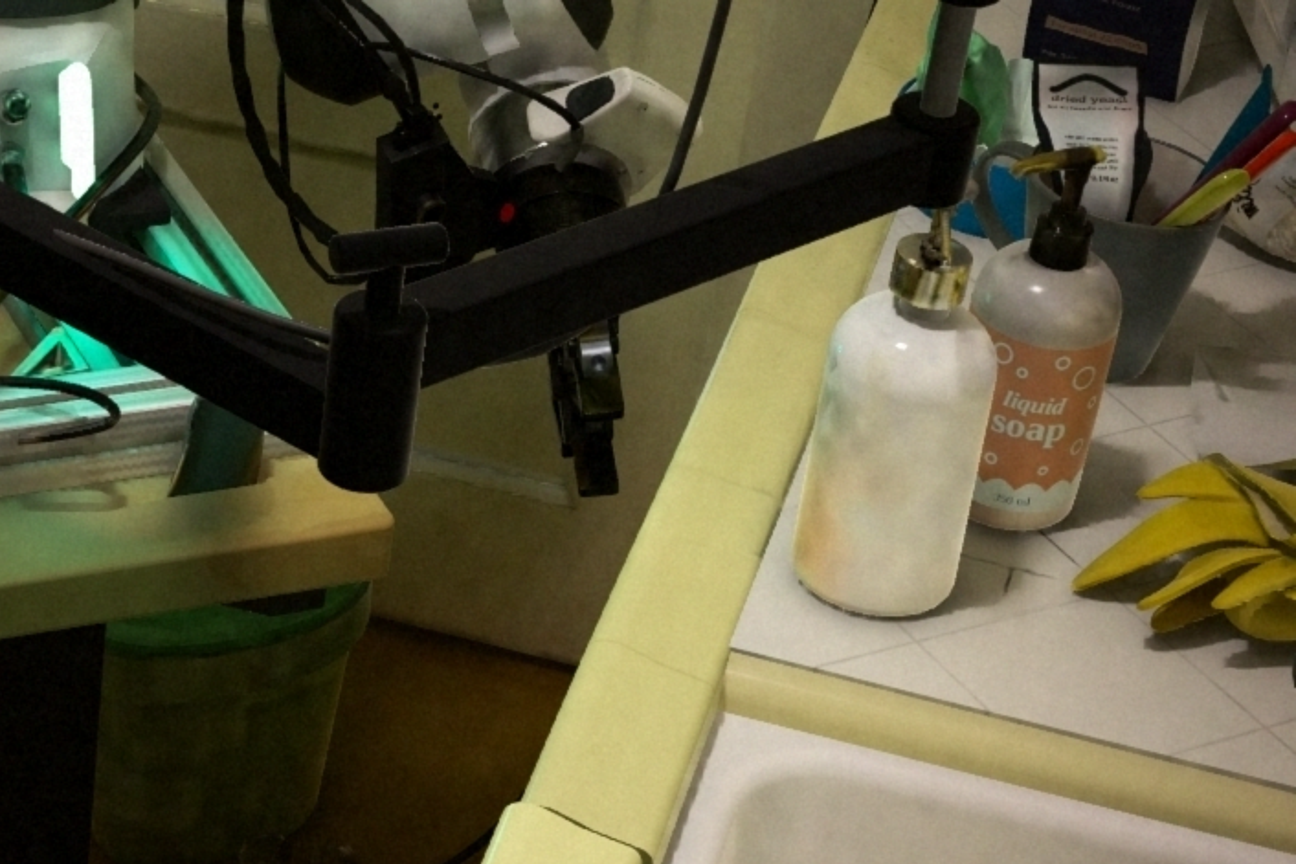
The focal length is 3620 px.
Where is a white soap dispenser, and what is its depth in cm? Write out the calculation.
Pixel: (896, 466)
Endpoints: (811, 439), (976, 472)
Size in the image = sqrt((976 - 811)**2 + (472 - 439)**2) = 168 px
Actual size ~ 7.3 cm
Depth = focal length * actual size / size in the image = 3620 * 7.3 / 168 = 157.3 cm
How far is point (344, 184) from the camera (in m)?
2.930
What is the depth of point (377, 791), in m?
2.953
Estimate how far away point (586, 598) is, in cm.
306.0
